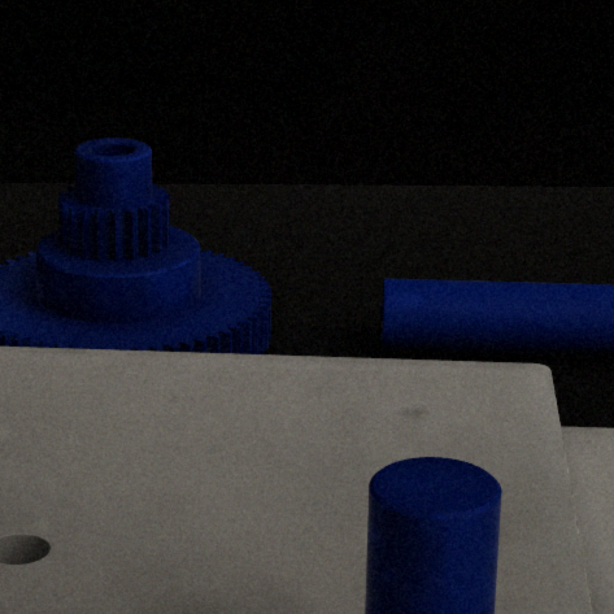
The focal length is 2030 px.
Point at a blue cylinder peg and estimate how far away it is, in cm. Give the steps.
Pixel: (421, 513)
Opposite edges: (367, 534), (498, 538)
Apparent size = sqrt((498 - 367)**2 + (538 - 534)**2) = 131 px
Actual size ~ 1.5 cm
Distance from the camera = focal length * actual size / apparent size = 2030 * 1.5 / 131 = 23.2 cm
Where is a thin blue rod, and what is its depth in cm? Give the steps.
Pixel: (501, 314)
Opposite edges: (503, 352), (505, 281)
Apparent size = sqrt((505 - 503)**2 + (352 - 281)**2) = 71 px
Actual size ~ 1.5 cm
Distance from the camera = focal length * actual size / apparent size = 2030 * 1.5 / 71 = 42.9 cm
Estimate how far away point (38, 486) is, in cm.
31.7
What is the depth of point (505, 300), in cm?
41.2
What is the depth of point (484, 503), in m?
0.238
